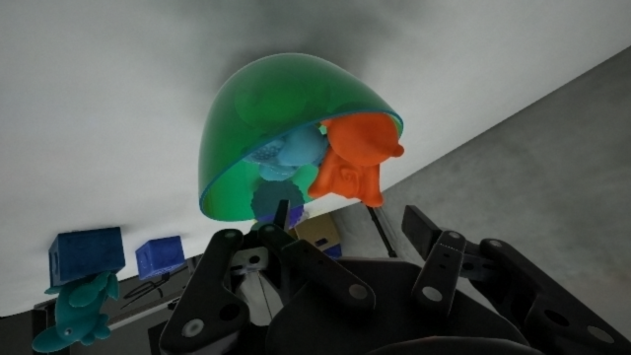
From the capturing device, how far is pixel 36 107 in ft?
0.40

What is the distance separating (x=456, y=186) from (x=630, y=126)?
426 mm

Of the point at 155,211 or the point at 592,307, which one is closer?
the point at 155,211

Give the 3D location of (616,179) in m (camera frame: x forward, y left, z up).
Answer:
(0.575, -0.795, -0.007)

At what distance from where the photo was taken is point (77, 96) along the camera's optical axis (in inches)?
4.92

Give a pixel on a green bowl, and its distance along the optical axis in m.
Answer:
(236,126), 0.103 m

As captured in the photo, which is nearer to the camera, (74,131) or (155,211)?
(74,131)

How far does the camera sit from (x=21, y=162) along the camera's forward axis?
14.8cm

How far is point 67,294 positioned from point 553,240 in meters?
1.11

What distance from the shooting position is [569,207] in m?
0.65

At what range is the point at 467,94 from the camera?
0.38 meters

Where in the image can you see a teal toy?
(84, 306)

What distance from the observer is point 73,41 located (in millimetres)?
103

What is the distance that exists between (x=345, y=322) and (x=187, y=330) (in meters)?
0.05

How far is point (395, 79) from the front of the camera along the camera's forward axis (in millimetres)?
244

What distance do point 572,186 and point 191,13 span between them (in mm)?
973

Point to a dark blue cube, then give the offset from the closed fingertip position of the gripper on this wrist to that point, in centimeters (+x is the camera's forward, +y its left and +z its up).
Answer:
(74, 251), offset (7.2, 29.5, -6.1)

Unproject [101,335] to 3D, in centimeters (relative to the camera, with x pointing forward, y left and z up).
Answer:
(24.1, 23.8, -17.5)

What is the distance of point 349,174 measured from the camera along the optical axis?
0.555 feet

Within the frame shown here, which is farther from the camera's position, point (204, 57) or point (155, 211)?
point (155, 211)

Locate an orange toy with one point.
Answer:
[374,130]
